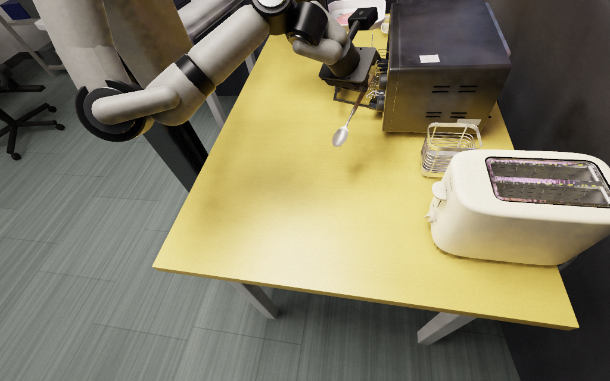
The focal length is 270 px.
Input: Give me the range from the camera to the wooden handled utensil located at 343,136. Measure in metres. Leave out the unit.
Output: 0.572
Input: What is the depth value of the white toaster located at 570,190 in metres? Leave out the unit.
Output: 0.416
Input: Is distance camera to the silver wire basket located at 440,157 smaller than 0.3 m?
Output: No
